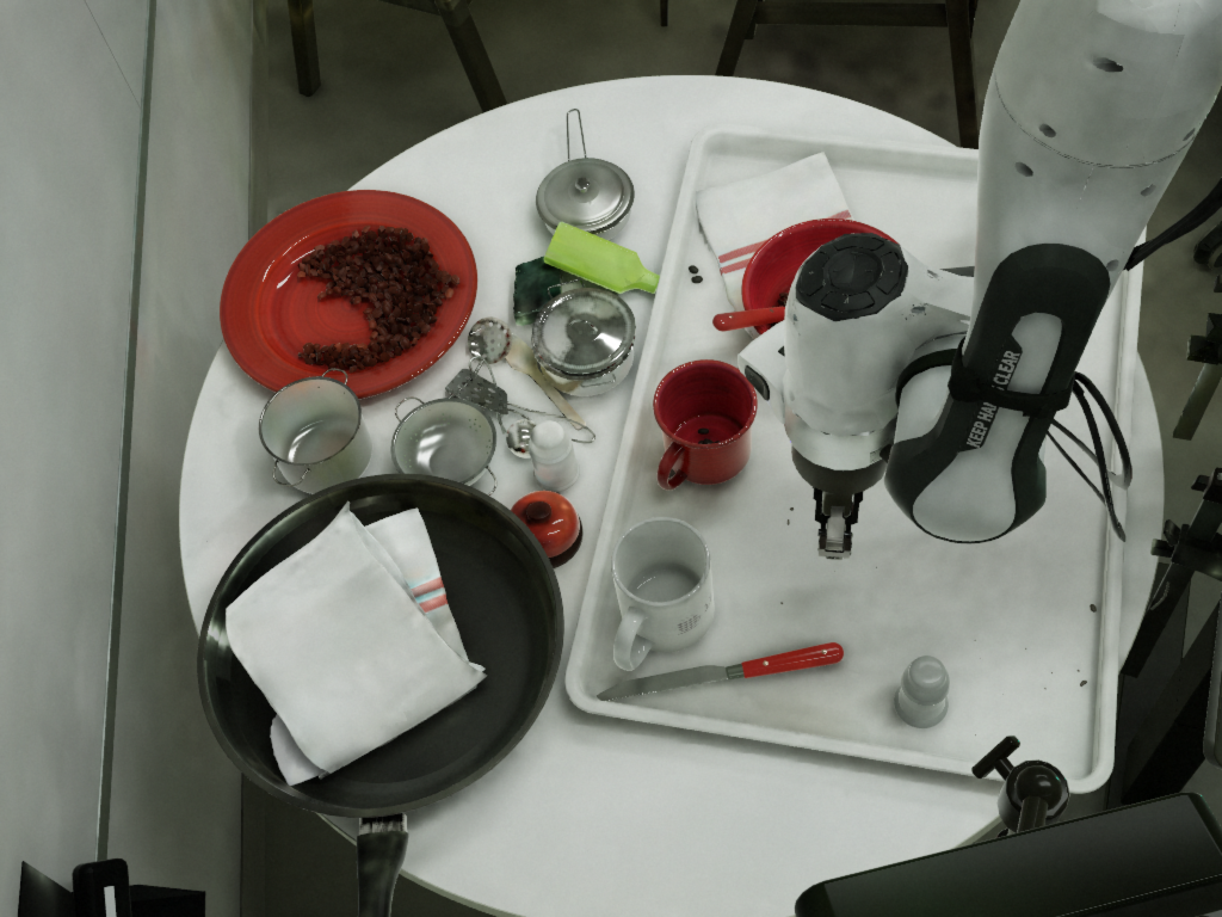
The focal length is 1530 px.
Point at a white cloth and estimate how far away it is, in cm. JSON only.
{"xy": [357, 669], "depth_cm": 126.7}
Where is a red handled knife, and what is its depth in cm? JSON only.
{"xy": [616, 693], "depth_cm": 129.5}
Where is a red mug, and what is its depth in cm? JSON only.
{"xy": [702, 392], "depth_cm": 139.9}
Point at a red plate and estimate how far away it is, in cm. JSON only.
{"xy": [252, 293], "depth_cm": 154.1}
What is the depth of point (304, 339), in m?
1.523
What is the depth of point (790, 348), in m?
1.019
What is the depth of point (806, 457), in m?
1.108
